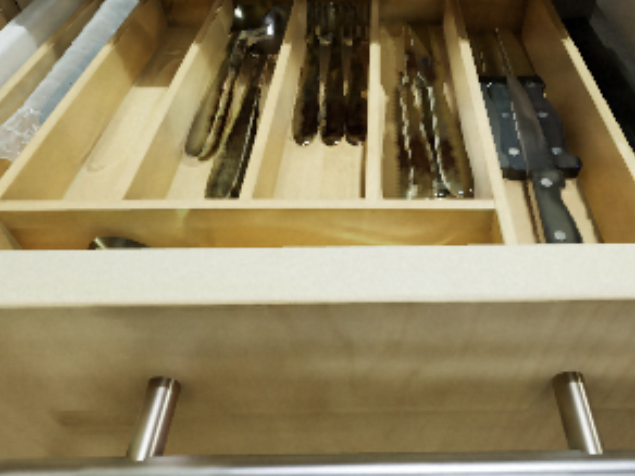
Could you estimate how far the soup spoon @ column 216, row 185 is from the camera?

Roughly 284 millimeters from the viewpoint.

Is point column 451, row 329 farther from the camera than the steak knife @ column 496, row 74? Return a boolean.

False

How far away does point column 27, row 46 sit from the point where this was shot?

That's 351 millimeters.

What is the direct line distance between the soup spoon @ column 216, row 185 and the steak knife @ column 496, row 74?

My estimate is 228 millimeters.

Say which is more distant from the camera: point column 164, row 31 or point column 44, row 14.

It's point column 164, row 31.

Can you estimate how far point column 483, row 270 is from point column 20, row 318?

Roughly 121 millimeters in a straight line.

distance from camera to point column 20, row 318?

About 136 millimeters.

